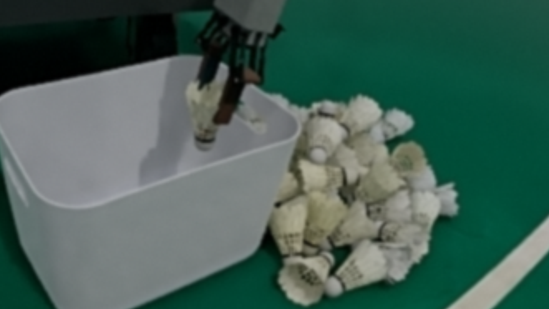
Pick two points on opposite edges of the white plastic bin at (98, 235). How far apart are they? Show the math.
Physical size: about 32.2 cm
Edges: (13, 214), (289, 157)
Size in pixels = sqrt((289 - 13)^2 + (214 - 157)^2) = 282 px
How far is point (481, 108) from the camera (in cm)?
122.4
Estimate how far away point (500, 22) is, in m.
1.892
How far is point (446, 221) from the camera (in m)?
0.838
